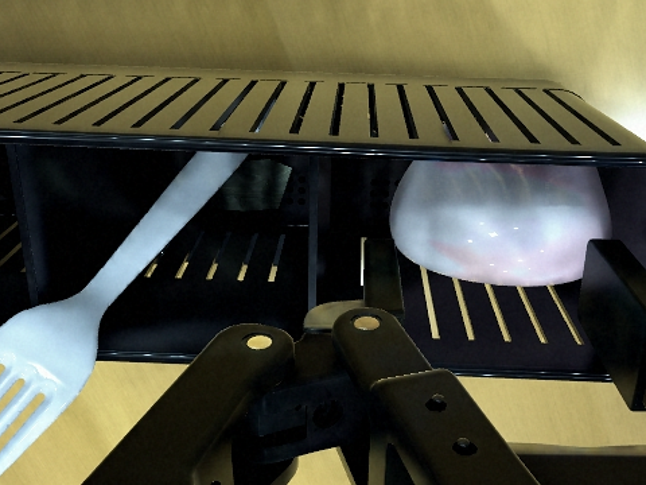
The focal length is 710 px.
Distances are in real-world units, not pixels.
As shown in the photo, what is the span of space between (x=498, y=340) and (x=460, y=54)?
11.6 cm

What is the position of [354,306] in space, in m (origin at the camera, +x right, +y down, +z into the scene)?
(0.006, 0.013, 0.140)

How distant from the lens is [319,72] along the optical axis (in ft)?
0.878

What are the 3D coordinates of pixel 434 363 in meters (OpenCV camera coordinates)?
(0.029, 0.032, 0.186)

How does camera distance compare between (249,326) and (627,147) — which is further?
(627,147)

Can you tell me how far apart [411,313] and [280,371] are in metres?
0.101

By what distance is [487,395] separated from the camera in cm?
32.3

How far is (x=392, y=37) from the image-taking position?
26.1 centimetres

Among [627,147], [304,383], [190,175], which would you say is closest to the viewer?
[304,383]

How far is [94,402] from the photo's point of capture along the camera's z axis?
336 mm

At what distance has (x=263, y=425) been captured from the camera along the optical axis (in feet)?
0.391

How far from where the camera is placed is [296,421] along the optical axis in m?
0.121

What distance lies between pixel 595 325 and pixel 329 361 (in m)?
0.069

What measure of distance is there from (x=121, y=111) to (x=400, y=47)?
0.361ft

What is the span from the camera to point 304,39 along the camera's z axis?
0.863 feet

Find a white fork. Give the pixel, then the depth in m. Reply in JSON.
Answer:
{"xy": [70, 338], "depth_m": 0.182}

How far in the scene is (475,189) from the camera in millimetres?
195

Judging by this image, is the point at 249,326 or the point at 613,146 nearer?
the point at 249,326
